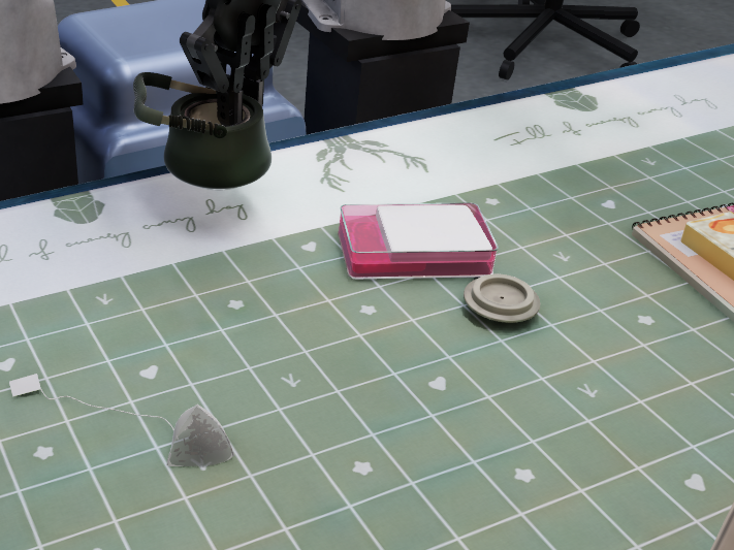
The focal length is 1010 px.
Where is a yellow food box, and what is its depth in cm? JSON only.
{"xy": [715, 240], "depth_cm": 85.6}
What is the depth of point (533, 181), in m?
0.99
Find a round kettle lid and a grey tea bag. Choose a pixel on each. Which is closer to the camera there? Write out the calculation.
Round kettle lid: pixel (502, 301), depth ≈ 81.2 cm
Grey tea bag: pixel (199, 441), depth ≈ 67.0 cm
Depths: 67.0 < 81.2
Closer: grey tea bag
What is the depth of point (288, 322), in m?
0.81
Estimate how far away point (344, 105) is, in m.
1.29
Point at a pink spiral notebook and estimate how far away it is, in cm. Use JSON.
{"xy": [669, 230], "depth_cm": 90.6}
